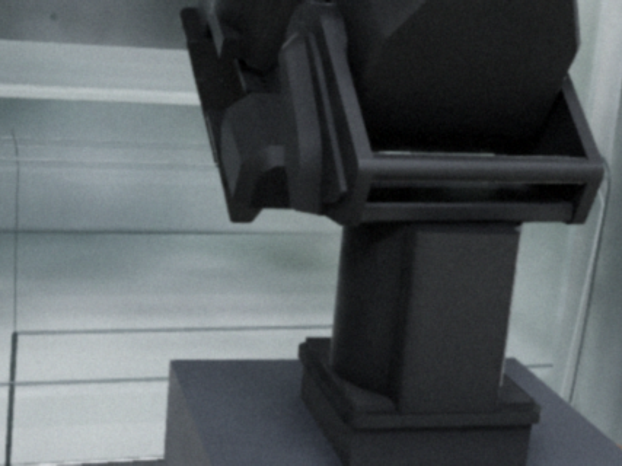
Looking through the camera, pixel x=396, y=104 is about 35.4 cm away.
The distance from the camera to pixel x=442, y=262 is 34.7 cm.
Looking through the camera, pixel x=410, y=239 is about 34.8 cm away.
